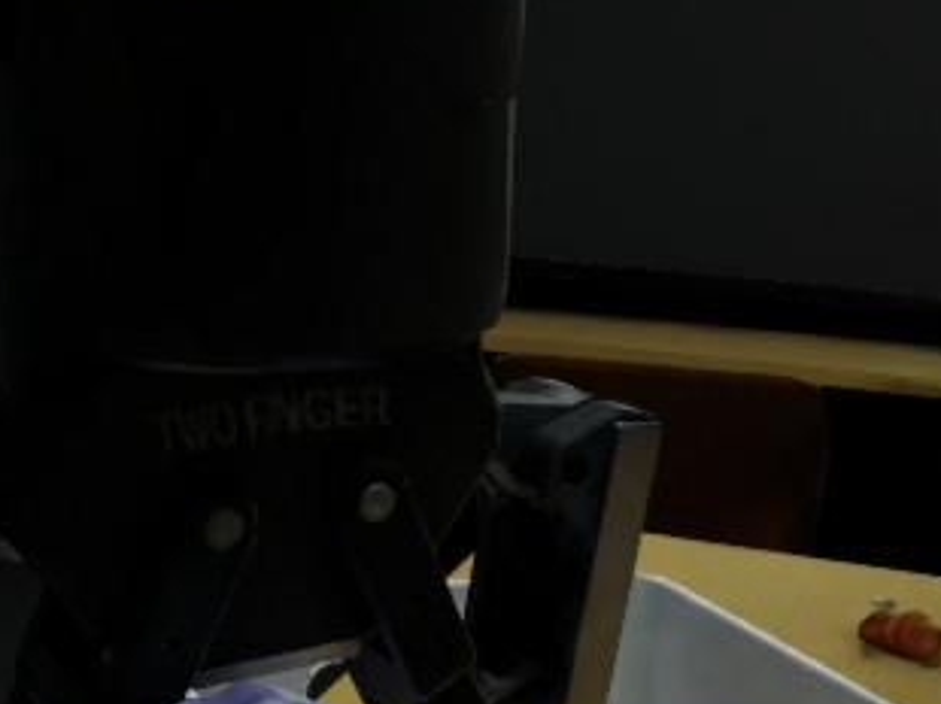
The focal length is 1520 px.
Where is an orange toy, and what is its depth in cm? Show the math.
Pixel: (906, 641)
Endpoints: (865, 616), (940, 649)
Apparent span = √((940 - 865)² + (649 - 616)²) = 82 px
Real span ≈ 6.1 cm
Distance = focal length · real span / apparent span = 1520 · 6.1 / 82 = 113.1 cm
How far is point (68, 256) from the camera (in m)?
0.192
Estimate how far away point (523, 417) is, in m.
0.249
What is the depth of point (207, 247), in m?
0.185
